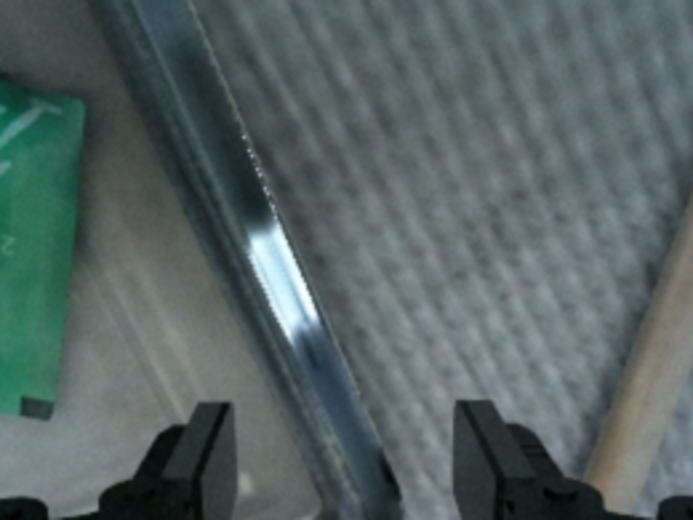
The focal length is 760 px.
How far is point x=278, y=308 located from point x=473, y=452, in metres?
0.07 m
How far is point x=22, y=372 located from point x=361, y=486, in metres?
0.10 m
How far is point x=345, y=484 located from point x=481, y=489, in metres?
0.08 m
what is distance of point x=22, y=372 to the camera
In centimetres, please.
20 cm
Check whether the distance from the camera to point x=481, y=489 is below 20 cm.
yes
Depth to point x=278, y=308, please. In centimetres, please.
19 cm
